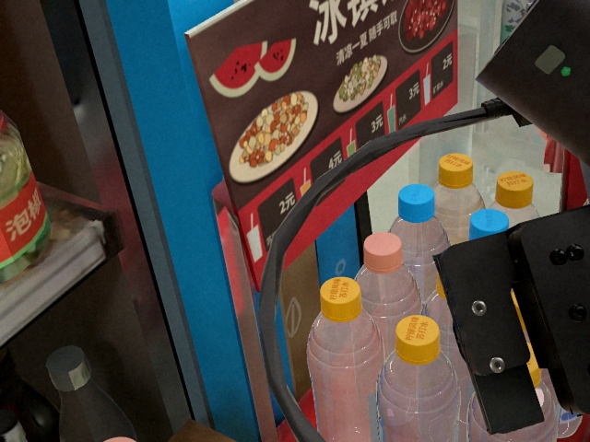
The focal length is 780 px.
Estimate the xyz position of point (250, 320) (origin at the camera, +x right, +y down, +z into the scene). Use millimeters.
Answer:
(-33, 73, 569)

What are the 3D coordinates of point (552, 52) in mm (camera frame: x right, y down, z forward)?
(55, -36, 167)

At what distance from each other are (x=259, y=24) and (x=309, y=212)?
0.273 meters

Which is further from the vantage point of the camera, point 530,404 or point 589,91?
point 530,404

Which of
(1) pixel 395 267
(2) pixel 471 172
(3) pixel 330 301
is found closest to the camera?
(3) pixel 330 301

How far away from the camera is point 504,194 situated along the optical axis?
0.659m

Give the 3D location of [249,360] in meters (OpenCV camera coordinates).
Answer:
(-0.036, 0.110, 0.612)

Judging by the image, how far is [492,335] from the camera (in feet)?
0.890

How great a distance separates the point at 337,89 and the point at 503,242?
0.325m

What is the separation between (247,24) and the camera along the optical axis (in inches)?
18.93

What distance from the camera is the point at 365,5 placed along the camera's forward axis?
583 millimetres

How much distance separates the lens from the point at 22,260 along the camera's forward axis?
1.692 ft

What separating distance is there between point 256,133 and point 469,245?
26.3 centimetres

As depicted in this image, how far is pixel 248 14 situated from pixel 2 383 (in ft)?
1.225

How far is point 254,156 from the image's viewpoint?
0.521m

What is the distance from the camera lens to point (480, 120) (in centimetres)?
28.4

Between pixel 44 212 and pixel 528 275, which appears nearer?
pixel 528 275

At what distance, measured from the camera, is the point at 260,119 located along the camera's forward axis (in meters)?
0.516

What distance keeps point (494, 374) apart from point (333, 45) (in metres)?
0.343

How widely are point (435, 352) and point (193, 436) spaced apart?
0.236 metres

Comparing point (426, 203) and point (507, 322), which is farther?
point (426, 203)

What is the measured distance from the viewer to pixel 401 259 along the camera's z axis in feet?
2.022

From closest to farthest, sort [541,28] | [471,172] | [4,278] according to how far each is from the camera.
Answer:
[541,28]
[4,278]
[471,172]
